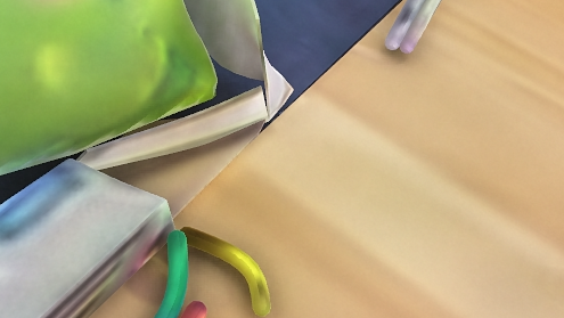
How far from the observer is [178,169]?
0.24 m

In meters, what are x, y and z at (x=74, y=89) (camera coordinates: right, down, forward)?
(-0.069, -0.023, 0.208)

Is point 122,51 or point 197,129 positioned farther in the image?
point 197,129

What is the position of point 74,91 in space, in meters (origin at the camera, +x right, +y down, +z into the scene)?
(-0.070, -0.023, 0.208)

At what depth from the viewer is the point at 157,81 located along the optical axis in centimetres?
22.9

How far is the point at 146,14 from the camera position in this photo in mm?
225

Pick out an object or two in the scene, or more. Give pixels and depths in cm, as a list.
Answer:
- short curved strand (209, 245): 21.6 cm
- curved green-blue strand (178, 276): 20.7 cm

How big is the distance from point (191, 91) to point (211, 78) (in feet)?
0.04

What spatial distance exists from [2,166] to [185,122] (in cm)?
6.4

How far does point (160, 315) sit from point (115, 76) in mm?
83

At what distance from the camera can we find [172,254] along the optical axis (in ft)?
0.69

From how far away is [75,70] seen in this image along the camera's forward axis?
20.7 cm

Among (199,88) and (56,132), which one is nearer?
(56,132)

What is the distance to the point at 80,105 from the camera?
211mm

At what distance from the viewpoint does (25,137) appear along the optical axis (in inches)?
8.00

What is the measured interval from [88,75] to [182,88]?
0.127ft

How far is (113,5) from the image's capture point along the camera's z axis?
21.7 cm

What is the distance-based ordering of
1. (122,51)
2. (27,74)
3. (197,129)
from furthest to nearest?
(197,129)
(122,51)
(27,74)
